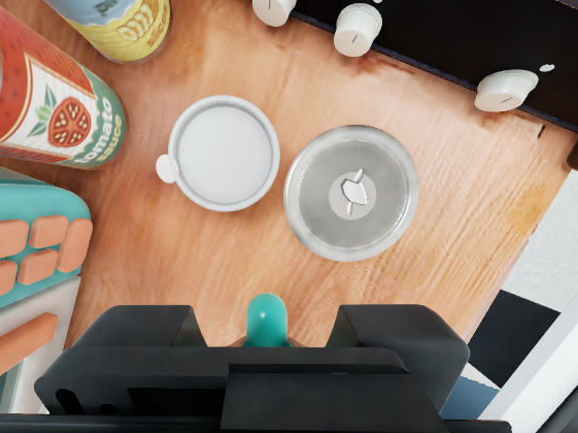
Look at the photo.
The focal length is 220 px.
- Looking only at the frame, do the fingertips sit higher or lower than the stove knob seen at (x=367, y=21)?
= Lower.
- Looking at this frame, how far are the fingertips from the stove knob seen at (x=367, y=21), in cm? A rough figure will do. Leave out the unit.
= 20
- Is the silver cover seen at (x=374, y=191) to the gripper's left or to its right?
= right
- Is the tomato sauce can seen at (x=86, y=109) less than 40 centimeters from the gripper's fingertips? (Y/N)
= Y.
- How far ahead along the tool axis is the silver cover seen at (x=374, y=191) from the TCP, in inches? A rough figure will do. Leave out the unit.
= 2
